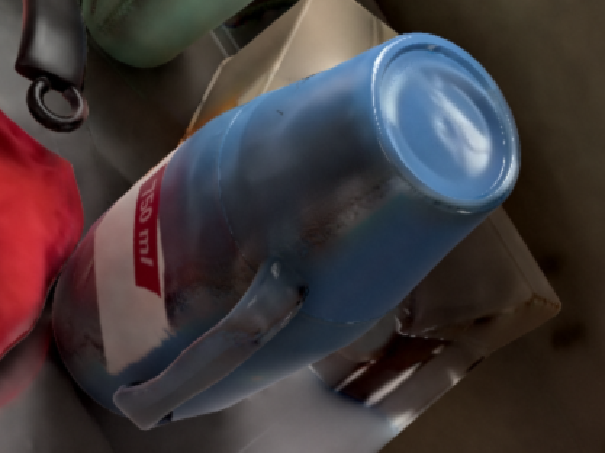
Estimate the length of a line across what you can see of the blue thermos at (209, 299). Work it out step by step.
Actual span ≈ 10.1 cm
Opposite edges: (127, 191), (274, 383)
Span in pixels = √((274 − 127)² + (383 − 191)²) = 242 px
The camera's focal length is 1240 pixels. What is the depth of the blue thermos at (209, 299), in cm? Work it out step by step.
Distance = focal length × actual span ÷ span in pixels = 1240 × 10.1 ÷ 242 = 51.8 cm
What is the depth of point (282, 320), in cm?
43.8
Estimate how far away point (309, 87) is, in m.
0.450
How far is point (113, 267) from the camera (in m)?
0.521
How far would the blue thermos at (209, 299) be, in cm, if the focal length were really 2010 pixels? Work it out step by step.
Distance = focal length × actual span ÷ span in pixels = 2010 × 10.1 ÷ 242 = 83.9 cm
